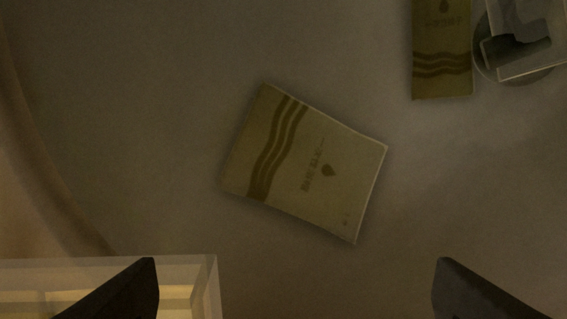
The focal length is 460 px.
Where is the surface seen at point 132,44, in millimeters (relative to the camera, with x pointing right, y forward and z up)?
(-79, 245, 61)

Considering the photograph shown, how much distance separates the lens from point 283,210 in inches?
11.35

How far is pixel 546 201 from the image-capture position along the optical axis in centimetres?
28.8

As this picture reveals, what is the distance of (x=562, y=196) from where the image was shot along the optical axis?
28.3cm

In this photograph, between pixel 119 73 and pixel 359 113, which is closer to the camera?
pixel 119 73

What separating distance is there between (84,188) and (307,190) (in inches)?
5.15

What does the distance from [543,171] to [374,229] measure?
4.54 inches

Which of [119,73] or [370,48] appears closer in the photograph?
[119,73]

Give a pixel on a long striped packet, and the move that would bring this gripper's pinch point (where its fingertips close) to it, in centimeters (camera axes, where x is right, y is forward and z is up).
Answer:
(450, 68), offset (11.2, 20.0, 9.3)

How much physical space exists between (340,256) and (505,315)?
212mm

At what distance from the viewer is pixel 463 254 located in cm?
28.7

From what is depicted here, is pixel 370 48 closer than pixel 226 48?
No

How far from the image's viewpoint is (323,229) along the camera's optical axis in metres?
0.304

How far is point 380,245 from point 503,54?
0.151 metres

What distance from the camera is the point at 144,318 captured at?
11.1cm

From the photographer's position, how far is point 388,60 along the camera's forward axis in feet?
1.073

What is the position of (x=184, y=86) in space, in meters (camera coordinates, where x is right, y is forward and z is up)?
(-0.058, 0.271, 0.042)

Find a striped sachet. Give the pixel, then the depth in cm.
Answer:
(328, 163), 29.9 cm

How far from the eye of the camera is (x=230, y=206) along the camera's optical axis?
0.926ft
